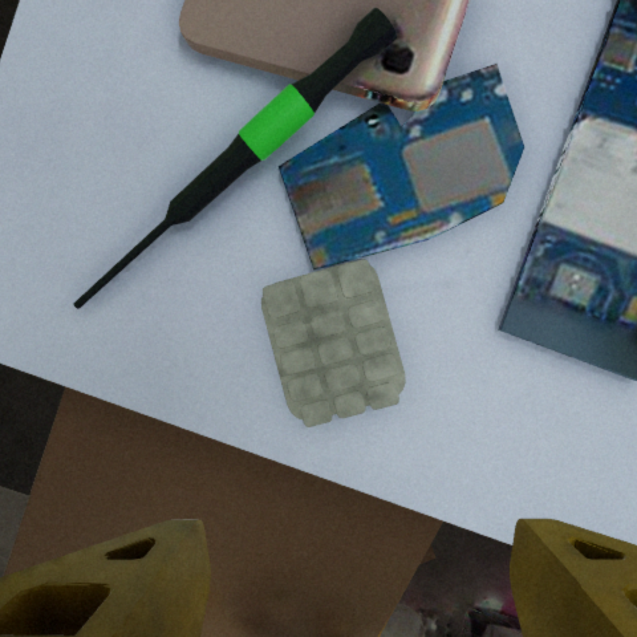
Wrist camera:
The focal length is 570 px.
Let's figure out how wide the blue board @ (443,154) is. [millimeters] 47
For a two-finger grasp, how wide is the grey rubber keypad, in millimeters? 40
Could you tell me how long the blue board @ (443,154) is in the real world, in millimeters? 77
